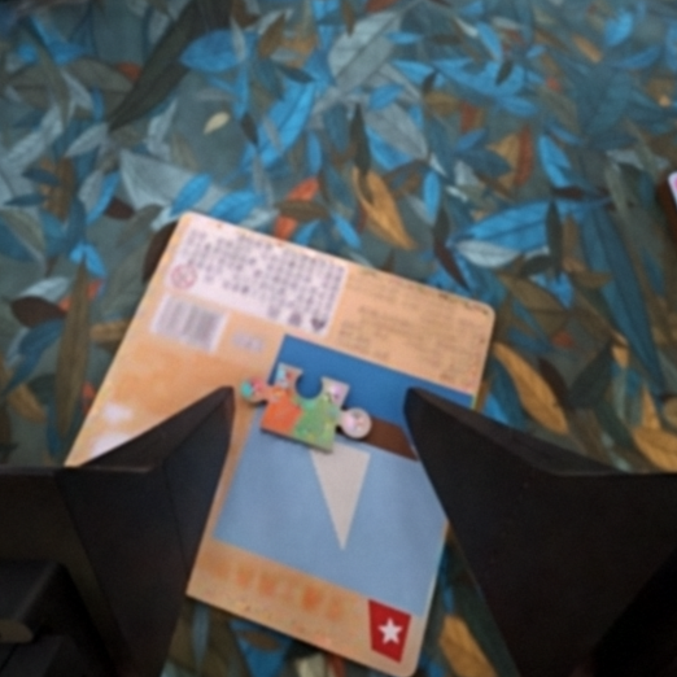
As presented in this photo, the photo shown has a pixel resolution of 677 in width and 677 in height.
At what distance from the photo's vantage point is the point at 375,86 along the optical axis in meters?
0.19

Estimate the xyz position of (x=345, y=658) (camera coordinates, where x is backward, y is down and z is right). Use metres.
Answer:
(-0.100, 0.118, 0.000)

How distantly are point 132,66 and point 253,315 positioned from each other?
15.4cm

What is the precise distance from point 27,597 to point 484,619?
0.15 meters

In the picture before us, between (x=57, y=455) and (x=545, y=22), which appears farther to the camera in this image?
(x=545, y=22)

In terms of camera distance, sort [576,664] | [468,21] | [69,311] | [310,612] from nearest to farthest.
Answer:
[576,664] → [310,612] → [69,311] → [468,21]

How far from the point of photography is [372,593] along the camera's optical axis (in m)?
0.10

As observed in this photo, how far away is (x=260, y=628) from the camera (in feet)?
0.32

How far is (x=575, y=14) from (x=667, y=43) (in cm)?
5.1

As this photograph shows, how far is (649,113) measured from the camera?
213 millimetres

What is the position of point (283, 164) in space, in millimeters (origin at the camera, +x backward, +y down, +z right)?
(-164, -83, -34)

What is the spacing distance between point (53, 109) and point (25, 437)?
0.542ft

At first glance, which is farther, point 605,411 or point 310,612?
point 605,411

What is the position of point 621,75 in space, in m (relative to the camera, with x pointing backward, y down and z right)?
(-0.221, -0.135, 0.142)

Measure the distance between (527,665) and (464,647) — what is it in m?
0.07

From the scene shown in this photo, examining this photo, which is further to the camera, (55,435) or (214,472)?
(55,435)

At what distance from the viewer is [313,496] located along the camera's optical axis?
111mm

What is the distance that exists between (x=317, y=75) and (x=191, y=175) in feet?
0.29

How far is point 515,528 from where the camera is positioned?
66 millimetres

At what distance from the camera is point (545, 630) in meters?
0.06

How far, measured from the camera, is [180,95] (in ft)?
0.54

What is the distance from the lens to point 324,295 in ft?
0.46

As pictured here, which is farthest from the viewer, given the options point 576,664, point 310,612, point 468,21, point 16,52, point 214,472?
point 468,21
